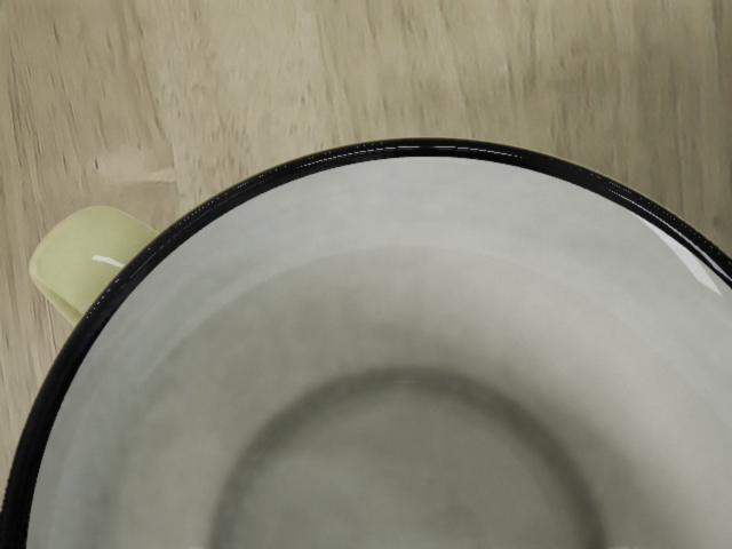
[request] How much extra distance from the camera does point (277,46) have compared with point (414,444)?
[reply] Around 5.4 cm, I think.
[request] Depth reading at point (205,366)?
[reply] 10.9 cm, roughly.
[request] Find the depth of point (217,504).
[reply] The camera is 14.7 cm from point (217,504).
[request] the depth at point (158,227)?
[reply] About 22.5 cm.
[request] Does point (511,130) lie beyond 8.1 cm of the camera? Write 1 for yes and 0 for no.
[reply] 1
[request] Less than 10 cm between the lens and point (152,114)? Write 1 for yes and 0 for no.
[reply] 0
